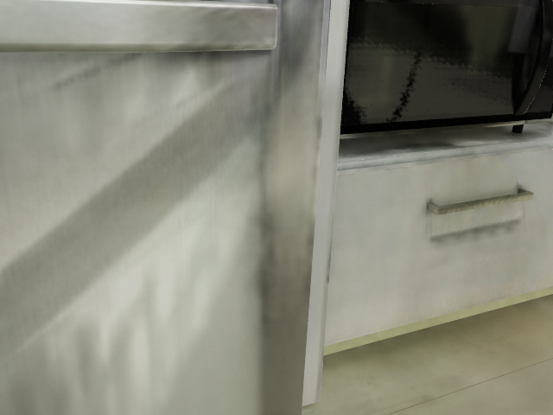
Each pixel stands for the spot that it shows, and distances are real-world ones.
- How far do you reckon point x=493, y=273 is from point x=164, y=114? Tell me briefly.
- 34.5 in
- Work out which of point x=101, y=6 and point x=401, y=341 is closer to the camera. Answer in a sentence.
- It looks like point x=101, y=6 is nearer.
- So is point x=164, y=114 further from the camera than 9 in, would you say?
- Yep
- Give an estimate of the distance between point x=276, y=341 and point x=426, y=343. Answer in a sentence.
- They're about 26.6 in apart.
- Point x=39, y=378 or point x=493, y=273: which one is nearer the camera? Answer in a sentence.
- It's point x=39, y=378.
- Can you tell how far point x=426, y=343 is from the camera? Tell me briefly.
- Roughly 44.2 in from the viewpoint.
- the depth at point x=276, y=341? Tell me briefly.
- Estimated at 21.9 in.
